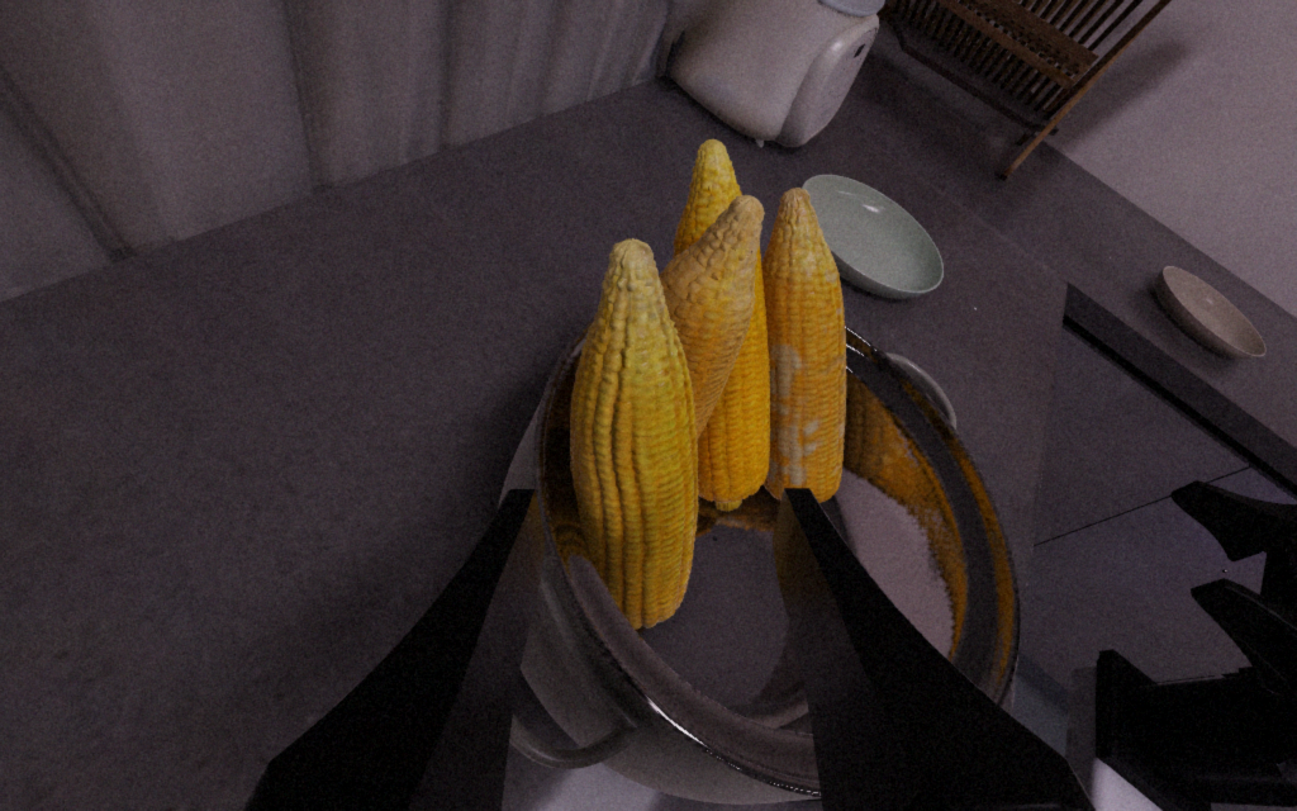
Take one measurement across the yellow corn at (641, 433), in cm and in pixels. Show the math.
Physical size: about 4.8 cm
Endpoints: (570, 435), (697, 432)
Apparent size = sqrt((697 - 570)^2 + (435 - 432)^2) = 127 px
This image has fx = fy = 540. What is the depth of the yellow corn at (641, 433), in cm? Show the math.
Depth = focal length * physical size / apparent size = 540 * 4.8 / 127 = 20.4 cm
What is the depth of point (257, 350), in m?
0.33
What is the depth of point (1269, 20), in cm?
95.0
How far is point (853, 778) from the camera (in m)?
0.09
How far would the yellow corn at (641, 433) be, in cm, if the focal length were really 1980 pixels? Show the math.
Depth = focal length * physical size / apparent size = 1980 * 4.8 / 127 = 74.8 cm
